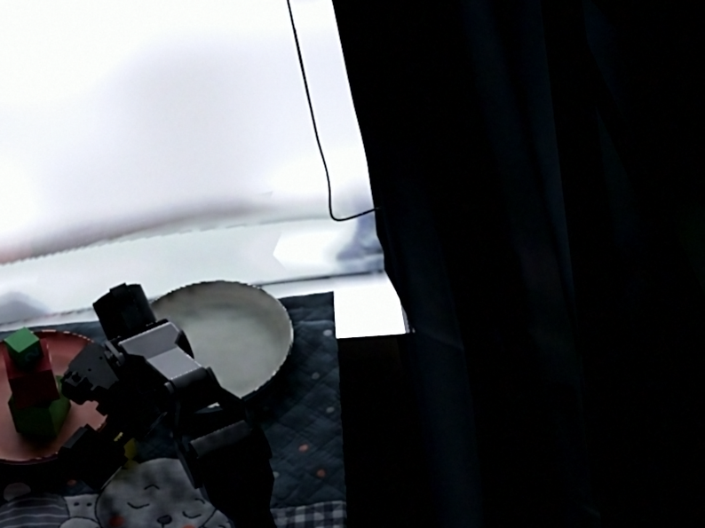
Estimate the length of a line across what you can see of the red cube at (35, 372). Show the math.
Physical size ≈ 5.2 cm
Endpoints: (8, 379), (53, 368)
Size in the image = √((53 − 8)² + (379 − 368)²) = 46 px
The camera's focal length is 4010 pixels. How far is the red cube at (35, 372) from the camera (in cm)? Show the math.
Distance = focal length × physical size / size in the image = 4010 × 5.2 / 46 = 453.3 cm
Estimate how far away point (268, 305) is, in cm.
453.2
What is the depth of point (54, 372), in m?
4.46
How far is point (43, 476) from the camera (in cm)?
444.2
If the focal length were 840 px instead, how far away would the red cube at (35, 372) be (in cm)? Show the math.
Distance = focal length × physical size / size in the image = 840 × 5.2 / 46 = 95.0 cm
